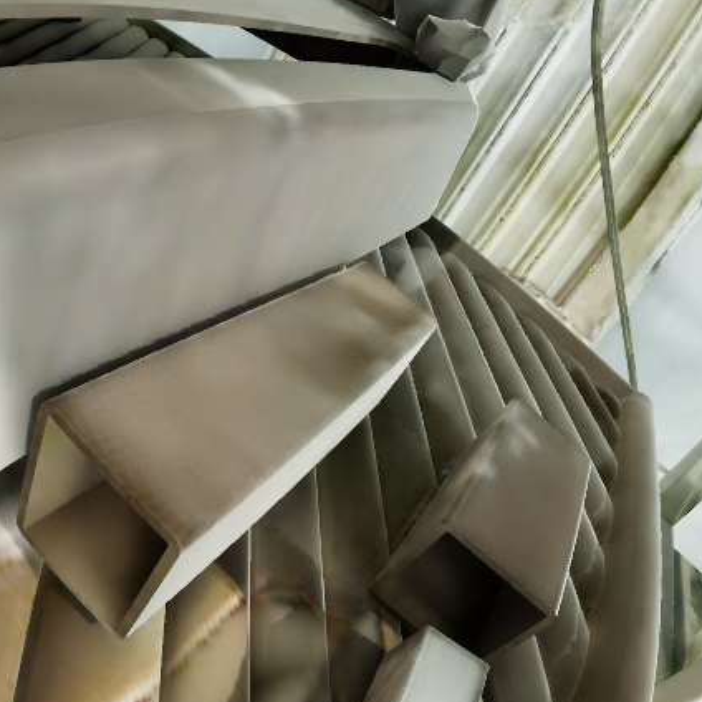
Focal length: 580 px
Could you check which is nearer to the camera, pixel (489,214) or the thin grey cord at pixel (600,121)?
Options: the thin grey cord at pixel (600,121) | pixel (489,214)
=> the thin grey cord at pixel (600,121)
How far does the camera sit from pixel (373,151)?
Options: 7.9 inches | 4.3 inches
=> 4.3 inches
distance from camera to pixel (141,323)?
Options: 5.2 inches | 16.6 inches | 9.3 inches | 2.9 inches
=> 2.9 inches
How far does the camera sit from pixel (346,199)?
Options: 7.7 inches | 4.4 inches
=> 4.4 inches
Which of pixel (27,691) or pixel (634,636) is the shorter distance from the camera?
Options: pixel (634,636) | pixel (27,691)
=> pixel (27,691)
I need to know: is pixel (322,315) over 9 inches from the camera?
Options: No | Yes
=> No
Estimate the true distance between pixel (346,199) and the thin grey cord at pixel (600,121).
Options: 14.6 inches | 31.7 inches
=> 14.6 inches
